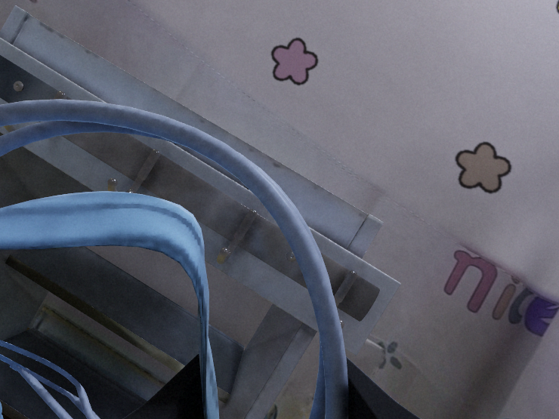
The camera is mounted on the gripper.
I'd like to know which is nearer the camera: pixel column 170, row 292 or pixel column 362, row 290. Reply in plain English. Of pixel column 170, row 292 and pixel column 362, row 290, nearest the camera position is pixel column 362, row 290.
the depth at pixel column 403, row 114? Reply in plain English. In camera coordinates, pixel column 403, row 114 has a depth of 0.53 m.
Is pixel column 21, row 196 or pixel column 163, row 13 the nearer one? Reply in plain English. Of pixel column 21, row 196 and pixel column 163, row 13, nearest the camera position is pixel column 21, row 196.
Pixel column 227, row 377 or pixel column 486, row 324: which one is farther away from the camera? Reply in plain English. Of pixel column 227, row 377 and pixel column 486, row 324, the more distant from the viewpoint is pixel column 486, row 324.
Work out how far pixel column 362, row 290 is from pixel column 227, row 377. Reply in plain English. In the real scene, pixel column 362, row 290 and pixel column 227, row 377 are separated by 0.24 m, point to point.
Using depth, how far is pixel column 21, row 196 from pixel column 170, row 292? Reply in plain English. Pixel column 170, row 292 lies at a distance from pixel column 21, row 196 of about 0.27 m.
